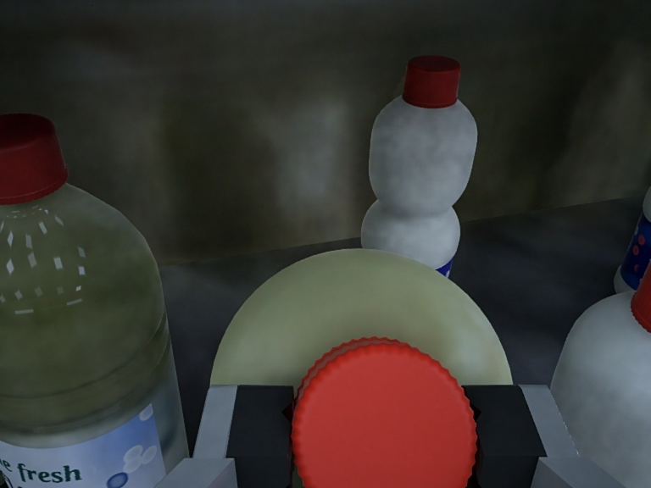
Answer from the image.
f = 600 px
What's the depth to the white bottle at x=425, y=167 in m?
0.353 m

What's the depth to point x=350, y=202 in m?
0.569 m

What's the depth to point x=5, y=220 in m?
0.194 m

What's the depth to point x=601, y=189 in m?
0.649 m

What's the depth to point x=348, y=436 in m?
0.092 m

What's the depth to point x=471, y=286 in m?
0.522 m

